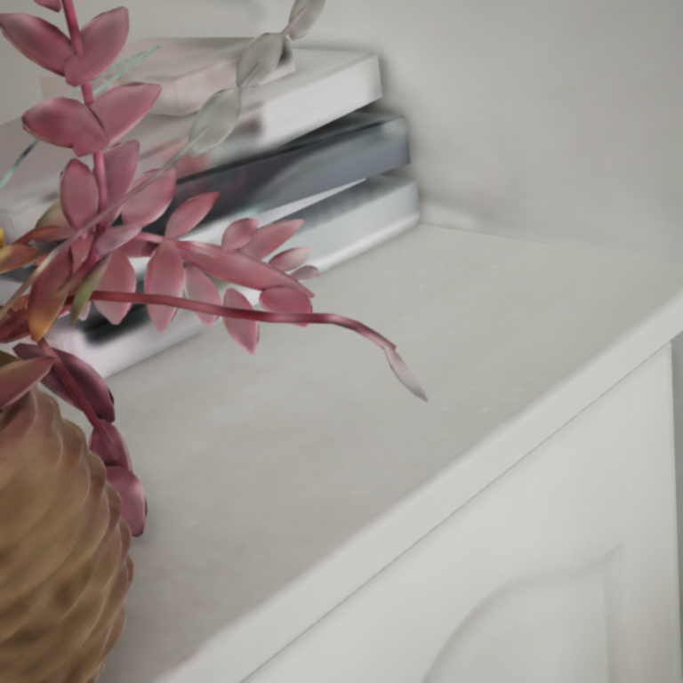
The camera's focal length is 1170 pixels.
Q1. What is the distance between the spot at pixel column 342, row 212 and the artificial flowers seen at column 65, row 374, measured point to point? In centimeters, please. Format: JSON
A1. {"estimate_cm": 34.0}

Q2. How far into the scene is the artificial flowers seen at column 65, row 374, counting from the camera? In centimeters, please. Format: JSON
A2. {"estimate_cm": 44.3}

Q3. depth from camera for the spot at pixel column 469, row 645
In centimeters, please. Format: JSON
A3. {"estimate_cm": 58.5}

